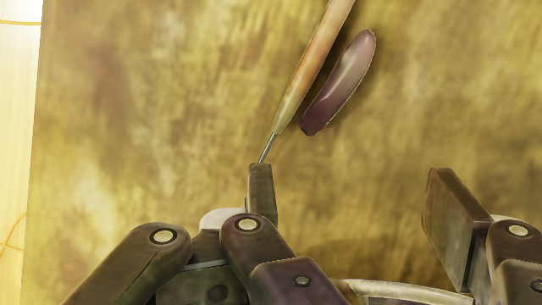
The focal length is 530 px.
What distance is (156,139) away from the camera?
0.241 meters

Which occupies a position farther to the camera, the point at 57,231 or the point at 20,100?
the point at 20,100

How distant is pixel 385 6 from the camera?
219 mm

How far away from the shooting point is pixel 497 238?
0.119 metres

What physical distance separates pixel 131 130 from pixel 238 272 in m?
0.147

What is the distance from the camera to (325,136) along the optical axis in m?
0.238

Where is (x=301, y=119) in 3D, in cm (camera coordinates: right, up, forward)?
(1.3, 1.4, 23.1)

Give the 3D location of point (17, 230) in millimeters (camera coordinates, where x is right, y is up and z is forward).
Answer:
(-527, -161, 1109)

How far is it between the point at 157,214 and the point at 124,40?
0.082 metres

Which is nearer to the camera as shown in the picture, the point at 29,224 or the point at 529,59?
the point at 529,59

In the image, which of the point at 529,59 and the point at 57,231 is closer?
the point at 529,59

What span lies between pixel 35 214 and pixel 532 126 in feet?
0.759

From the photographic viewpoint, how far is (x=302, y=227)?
25.2 centimetres

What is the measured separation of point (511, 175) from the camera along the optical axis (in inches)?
9.46

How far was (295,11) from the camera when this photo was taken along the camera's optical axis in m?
0.221

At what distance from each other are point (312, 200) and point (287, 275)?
0.154m

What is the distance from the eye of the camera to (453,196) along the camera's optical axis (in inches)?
5.71
